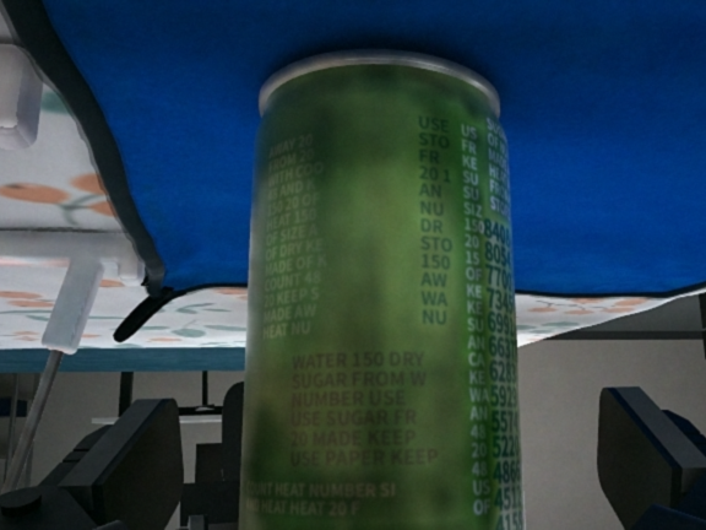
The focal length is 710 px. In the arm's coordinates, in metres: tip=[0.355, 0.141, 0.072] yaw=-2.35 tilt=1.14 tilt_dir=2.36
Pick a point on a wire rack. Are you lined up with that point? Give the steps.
Wire rack: at (26, 247)
Spot straight below the gripper: (385, 130)
Gap right in the image: about -0.139 m
Gap up in the image: about -0.114 m
Image right, in the arm's axes = (cos(yaw), sin(yaw)) = (cos(-2.35), sin(-2.35)) = (-0.703, -0.711)
Image up, in the arm's axes = (-sin(yaw), cos(yaw)) = (0.711, -0.703)
Move = gap right * image right + gap up * image up = -0.139 * (-0.703, -0.711) + (-0.114) * (0.711, -0.703) = (0.017, 0.179) m
New position = tip + move = (0.355, 0.141) + (0.017, 0.179) = (0.372, 0.320) m
Distance to move = sqrt(0.017^2 + 0.179^2) = 0.180 m
Lined up (within 0.02 m)? 0.180 >= 0.02, so no
